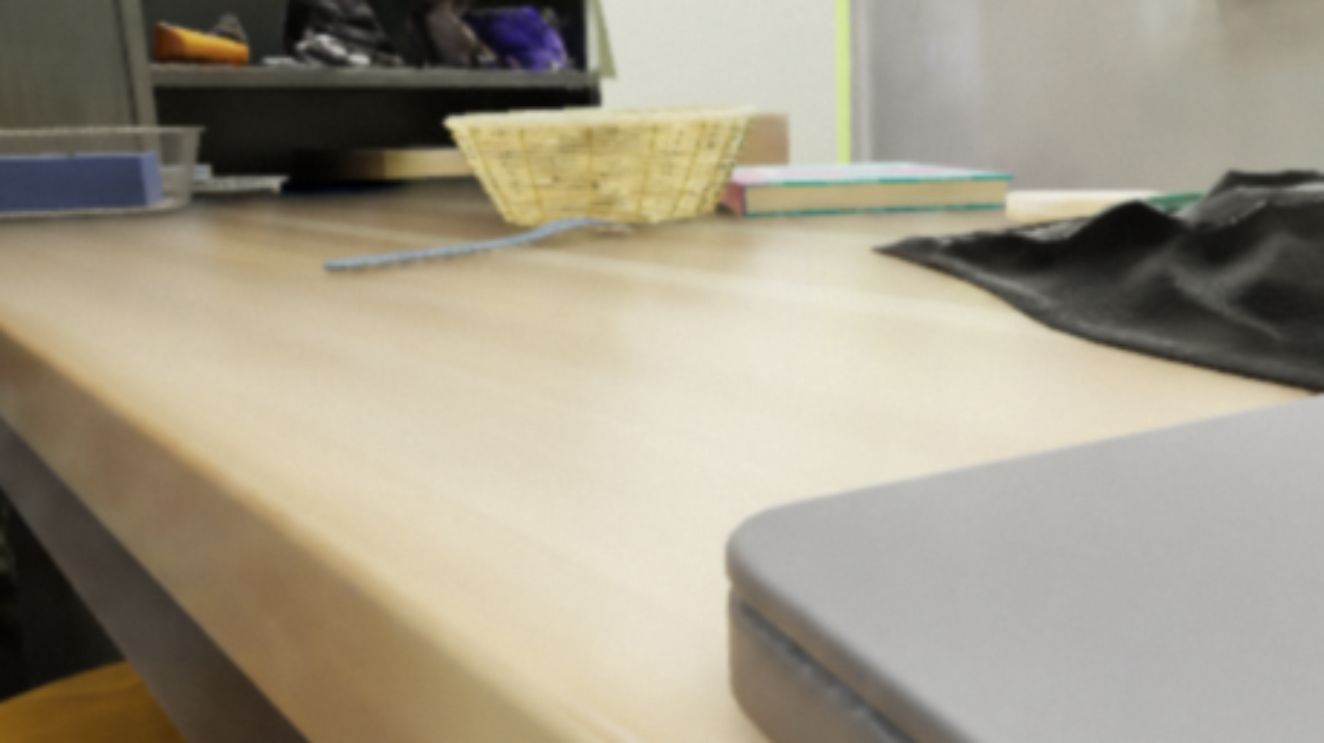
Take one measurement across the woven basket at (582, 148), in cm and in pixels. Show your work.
Real span ~ 15.2 cm
Edges: (471, 170), (736, 160)
Span in pixels = sqrt((736 - 471)**2 + (170 - 160)**2) = 265 px
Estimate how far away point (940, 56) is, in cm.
182.3
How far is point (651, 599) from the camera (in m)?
0.126
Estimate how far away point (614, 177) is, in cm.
57.4
